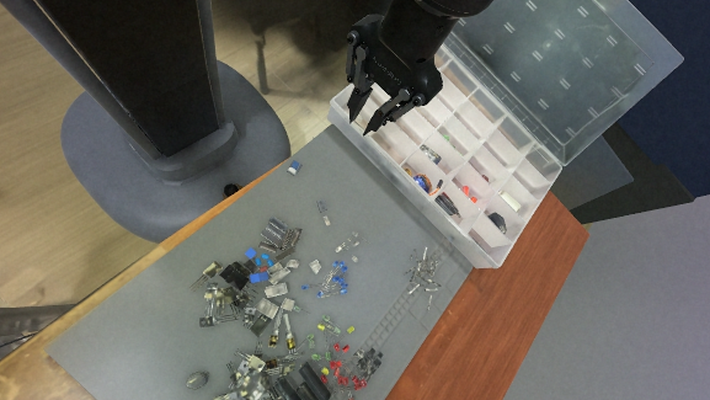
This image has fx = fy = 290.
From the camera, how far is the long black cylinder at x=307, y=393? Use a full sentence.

The estimated depth of the long black cylinder at x=307, y=393 from the camera is 31.0 cm.

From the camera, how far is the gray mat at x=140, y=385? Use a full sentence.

The estimated depth of the gray mat at x=140, y=385 from the camera is 28.5 cm.

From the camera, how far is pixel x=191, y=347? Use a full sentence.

The estimated depth of pixel x=191, y=347 from the camera is 30.5 cm.

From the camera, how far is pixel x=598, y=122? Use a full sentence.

The estimated depth of pixel x=598, y=122 from the camera is 47.9 cm.

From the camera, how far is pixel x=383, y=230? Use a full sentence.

The estimated depth of pixel x=383, y=230 from the camera is 40.4 cm.

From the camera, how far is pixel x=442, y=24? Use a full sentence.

The estimated depth of pixel x=442, y=24 from the camera is 19.7 cm.

